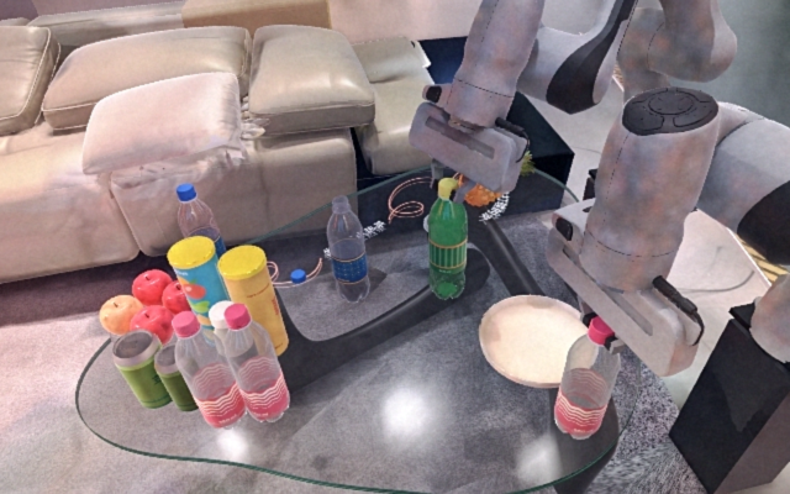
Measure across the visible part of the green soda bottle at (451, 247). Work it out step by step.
Actual size: about 6.1 cm
Opposite edges: (428, 247), (466, 247)
Size in pixels = 466 - 428 = 38 px
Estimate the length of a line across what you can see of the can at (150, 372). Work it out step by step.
Actual size: about 13.1 cm
Opposite edges: (125, 333), (170, 402)
Size in pixels = sqrt((170 - 125)^2 + (402 - 333)^2) = 82 px
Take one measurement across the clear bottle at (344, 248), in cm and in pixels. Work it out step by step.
Actual size: about 6.3 cm
Opposite edges: (329, 251), (365, 246)
Size in pixels = sqrt((365 - 329)^2 + (251 - 246)^2) = 36 px
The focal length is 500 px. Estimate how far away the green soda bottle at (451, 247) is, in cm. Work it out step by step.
Distance from the camera = focal length * actual size / size in pixels = 500 * 6.1 / 38 = 80.3 cm
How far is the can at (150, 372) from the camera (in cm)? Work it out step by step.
Distance from the camera = focal length * actual size / size in pixels = 500 * 13.1 / 82 = 79.9 cm
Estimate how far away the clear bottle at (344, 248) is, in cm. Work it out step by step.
Distance from the camera = focal length * actual size / size in pixels = 500 * 6.3 / 36 = 87.5 cm
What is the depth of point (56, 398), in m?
1.273
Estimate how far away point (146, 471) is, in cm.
110.9
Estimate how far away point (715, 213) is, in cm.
45.1
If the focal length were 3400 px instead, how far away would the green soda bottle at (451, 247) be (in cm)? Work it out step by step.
Distance from the camera = focal length * actual size / size in pixels = 3400 * 6.1 / 38 = 545.8 cm
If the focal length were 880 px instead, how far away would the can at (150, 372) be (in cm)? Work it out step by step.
Distance from the camera = focal length * actual size / size in pixels = 880 * 13.1 / 82 = 140.6 cm
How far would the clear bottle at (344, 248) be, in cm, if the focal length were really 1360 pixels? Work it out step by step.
Distance from the camera = focal length * actual size / size in pixels = 1360 * 6.3 / 36 = 238.0 cm
